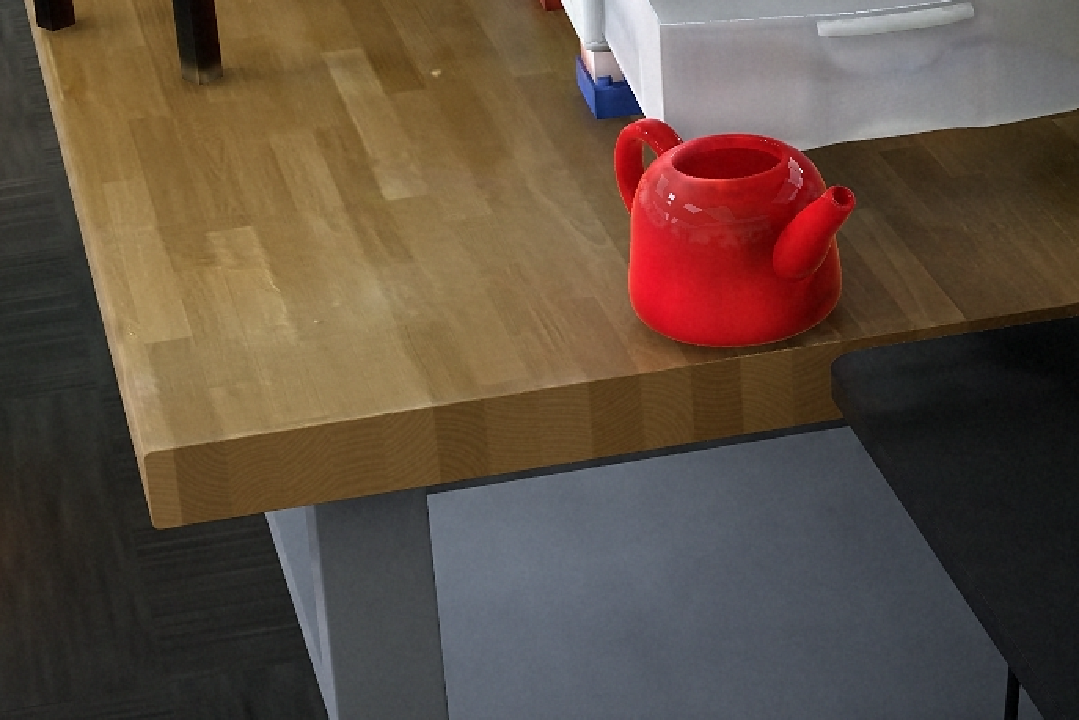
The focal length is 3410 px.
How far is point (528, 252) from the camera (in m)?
1.912
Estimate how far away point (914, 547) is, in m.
2.754
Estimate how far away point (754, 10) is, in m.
2.050
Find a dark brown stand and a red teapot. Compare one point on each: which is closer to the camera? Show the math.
Dark brown stand: at (192, 58), depth ≈ 220.4 cm
Red teapot: at (713, 209), depth ≈ 174.6 cm
Depths: 174.6 < 220.4
Answer: red teapot
